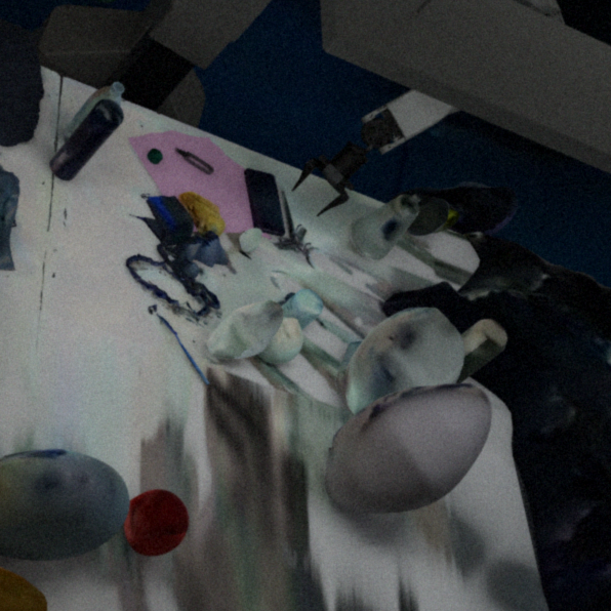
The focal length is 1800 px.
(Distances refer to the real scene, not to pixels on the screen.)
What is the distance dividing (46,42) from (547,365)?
5.037 ft

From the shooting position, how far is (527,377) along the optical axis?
4269 millimetres

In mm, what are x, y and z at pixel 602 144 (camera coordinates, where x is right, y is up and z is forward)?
(503, 274, 3065)

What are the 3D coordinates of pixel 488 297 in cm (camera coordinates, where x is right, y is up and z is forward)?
(43.4, 1.9, 429.7)

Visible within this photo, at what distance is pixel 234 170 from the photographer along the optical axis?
4170 millimetres

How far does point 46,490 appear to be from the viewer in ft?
10.379

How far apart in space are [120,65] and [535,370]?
1.290 meters

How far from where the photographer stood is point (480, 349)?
4.096m

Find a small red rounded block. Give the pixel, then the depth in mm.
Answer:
[158, 518], 3352 mm

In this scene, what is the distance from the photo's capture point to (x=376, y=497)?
373.4cm

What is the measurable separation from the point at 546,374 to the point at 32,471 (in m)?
1.530

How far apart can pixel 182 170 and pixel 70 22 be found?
836 millimetres

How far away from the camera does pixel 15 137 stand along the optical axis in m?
3.815

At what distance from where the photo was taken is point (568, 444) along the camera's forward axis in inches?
164.72

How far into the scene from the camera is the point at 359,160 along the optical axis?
3.928 meters
